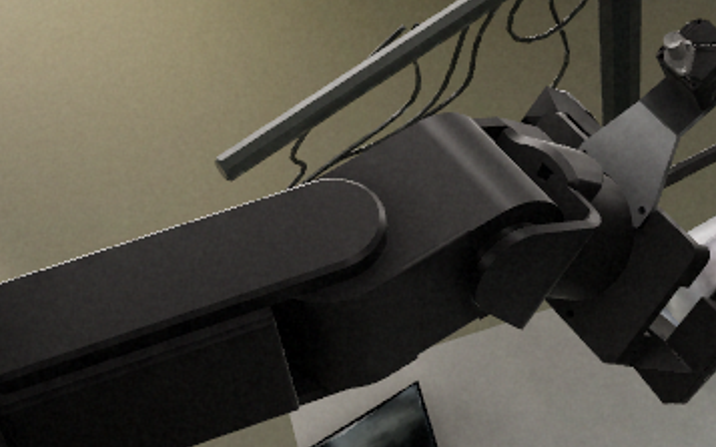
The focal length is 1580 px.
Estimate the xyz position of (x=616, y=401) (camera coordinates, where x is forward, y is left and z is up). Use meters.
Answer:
(0.792, -0.130, -0.090)

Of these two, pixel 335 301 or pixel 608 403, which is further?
pixel 608 403

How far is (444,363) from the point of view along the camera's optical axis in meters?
0.824

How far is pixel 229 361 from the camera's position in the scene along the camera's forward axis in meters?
0.570

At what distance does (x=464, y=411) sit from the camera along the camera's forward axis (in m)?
0.805

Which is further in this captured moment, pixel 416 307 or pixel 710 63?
pixel 710 63

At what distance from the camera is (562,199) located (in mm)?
625

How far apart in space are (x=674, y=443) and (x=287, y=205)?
0.288m

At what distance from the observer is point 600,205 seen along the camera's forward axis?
2.113 feet

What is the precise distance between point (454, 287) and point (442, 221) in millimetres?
29

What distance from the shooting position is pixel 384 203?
0.591m

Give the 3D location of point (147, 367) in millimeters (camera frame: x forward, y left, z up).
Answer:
(558, 73, -50)

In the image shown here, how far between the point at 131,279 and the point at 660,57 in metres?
0.237

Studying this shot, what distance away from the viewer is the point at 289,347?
604 mm

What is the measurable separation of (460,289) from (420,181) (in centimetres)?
4.4

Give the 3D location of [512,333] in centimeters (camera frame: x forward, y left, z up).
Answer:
(82.7, -8.1, -5.8)

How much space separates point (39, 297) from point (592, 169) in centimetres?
22.6

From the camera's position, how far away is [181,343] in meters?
0.560

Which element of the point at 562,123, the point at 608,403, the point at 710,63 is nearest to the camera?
the point at 710,63

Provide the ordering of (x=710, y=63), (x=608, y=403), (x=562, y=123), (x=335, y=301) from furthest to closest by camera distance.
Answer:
(x=608, y=403) → (x=562, y=123) → (x=710, y=63) → (x=335, y=301)

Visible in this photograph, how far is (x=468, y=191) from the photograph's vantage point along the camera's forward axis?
589 millimetres

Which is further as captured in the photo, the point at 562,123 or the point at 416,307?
the point at 562,123

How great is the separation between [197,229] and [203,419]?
0.236ft
